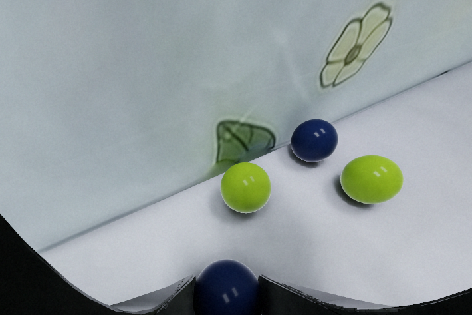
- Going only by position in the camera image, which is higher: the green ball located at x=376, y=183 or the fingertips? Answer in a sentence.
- In the camera image, the green ball located at x=376, y=183 appears higher than the fingertips.
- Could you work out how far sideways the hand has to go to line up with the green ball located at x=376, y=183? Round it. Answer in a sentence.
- The left/right displacement of the green ball located at x=376, y=183 relative to the tool tip is 9 cm to the right.
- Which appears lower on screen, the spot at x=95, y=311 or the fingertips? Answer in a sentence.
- In the camera image, the spot at x=95, y=311 appears lower than the fingertips.
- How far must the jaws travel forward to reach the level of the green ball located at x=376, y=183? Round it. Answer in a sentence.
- The forward offset of the green ball located at x=376, y=183 from the gripper's fingertips along the gripper's axis is 3 cm.
